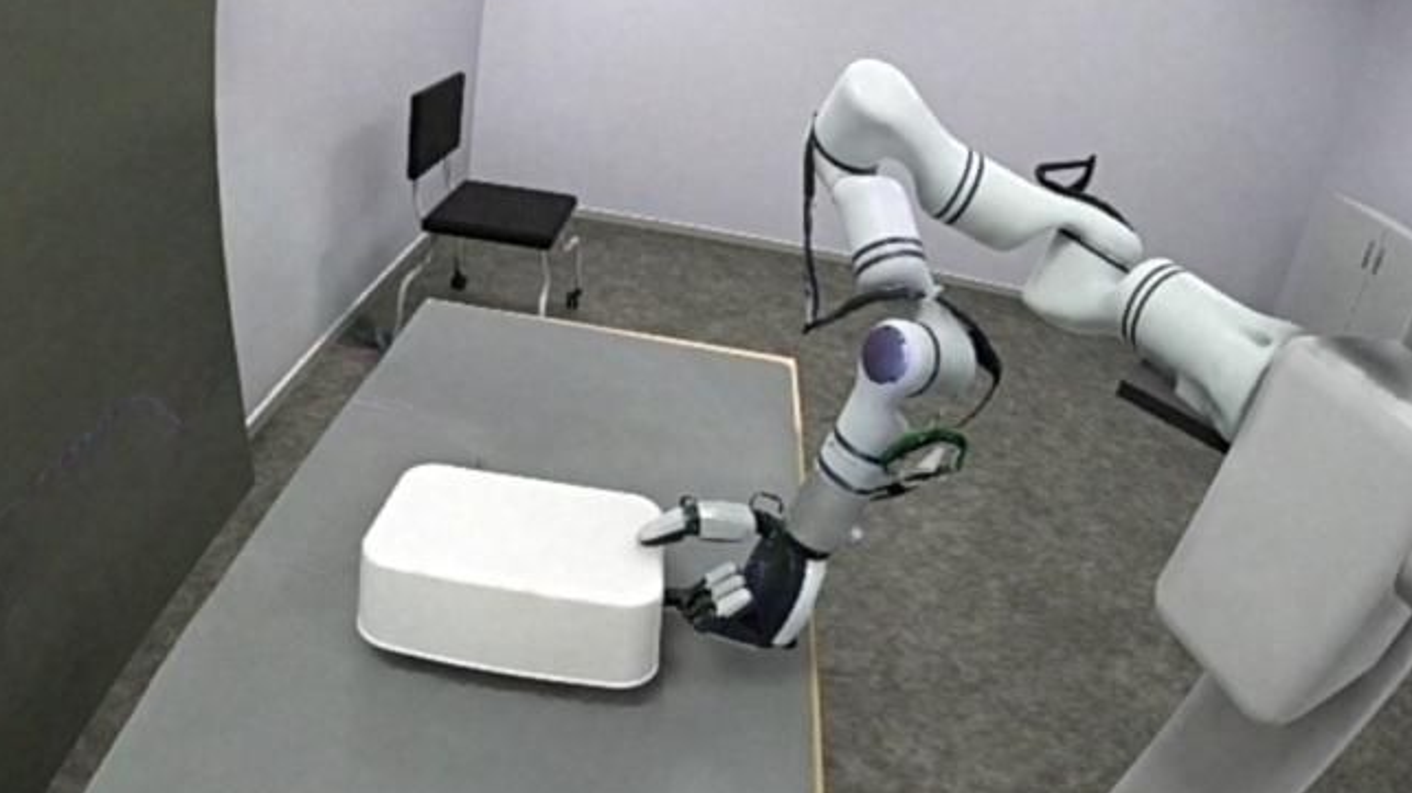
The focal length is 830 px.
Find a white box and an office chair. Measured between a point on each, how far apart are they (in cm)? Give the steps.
White box: pixel (471, 585), depth ≈ 63.8 cm
Office chair: pixel (528, 220), depth ≈ 250.6 cm
Gap in the image plane ≈ 70.1 cm
Depth gap = 250.6 − 63.8 = 186.8 cm
Straight-line distance = √(gap in the image plane² + depth gap²) = √(70.1² + 186.8²) = 199.5 cm
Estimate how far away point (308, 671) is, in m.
0.65
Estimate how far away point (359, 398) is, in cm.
103.2
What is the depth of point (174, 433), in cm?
151.1
